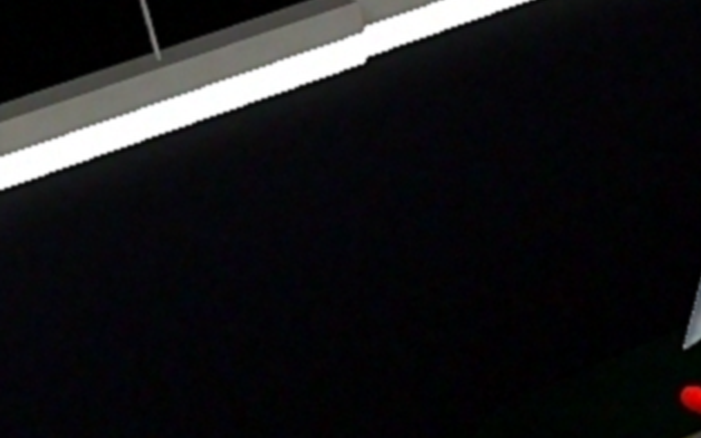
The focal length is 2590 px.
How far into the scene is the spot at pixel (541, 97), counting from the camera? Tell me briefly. The depth is 232 centimeters.
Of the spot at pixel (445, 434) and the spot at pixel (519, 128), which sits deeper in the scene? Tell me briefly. I think the spot at pixel (445, 434).
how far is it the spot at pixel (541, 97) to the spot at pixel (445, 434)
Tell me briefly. Close to 91 centimeters.
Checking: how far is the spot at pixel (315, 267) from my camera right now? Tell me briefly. I'd estimate 226 centimeters.
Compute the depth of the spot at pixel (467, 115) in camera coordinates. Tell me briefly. Somewhere near 229 centimeters.
